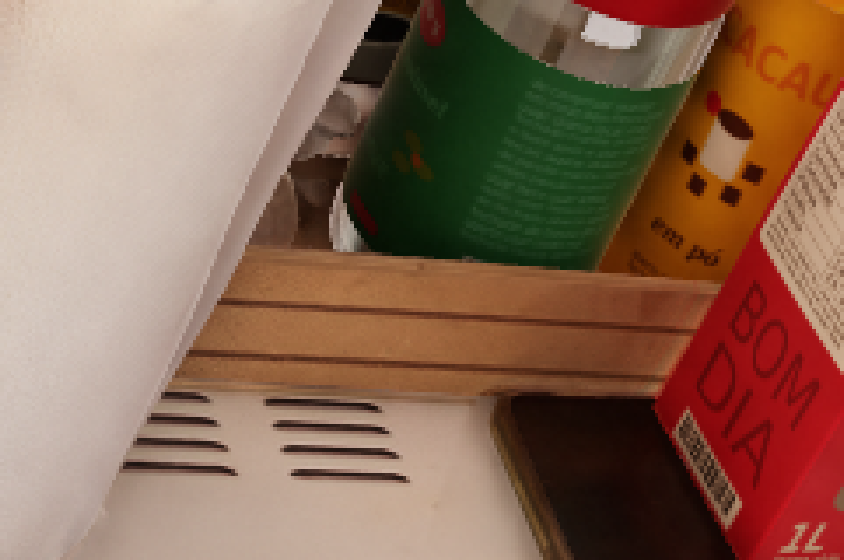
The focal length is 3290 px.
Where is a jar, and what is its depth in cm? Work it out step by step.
Pixel: (502, 110)
Opposite edges: (392, 64), (640, 187)
Size in the image = sqrt((640 - 392)^2 + (187 - 64)^2) = 277 px
True size ≈ 8.2 cm
Distance = focal length * true size / size in the image = 3290 * 8.2 / 277 = 97.4 cm
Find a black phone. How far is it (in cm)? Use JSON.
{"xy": [653, 526], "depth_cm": 95.9}
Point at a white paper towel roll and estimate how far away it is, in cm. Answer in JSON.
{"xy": [141, 138], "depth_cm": 77.2}
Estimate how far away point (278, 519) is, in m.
0.921
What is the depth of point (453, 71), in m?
0.951
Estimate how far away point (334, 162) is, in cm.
105.3
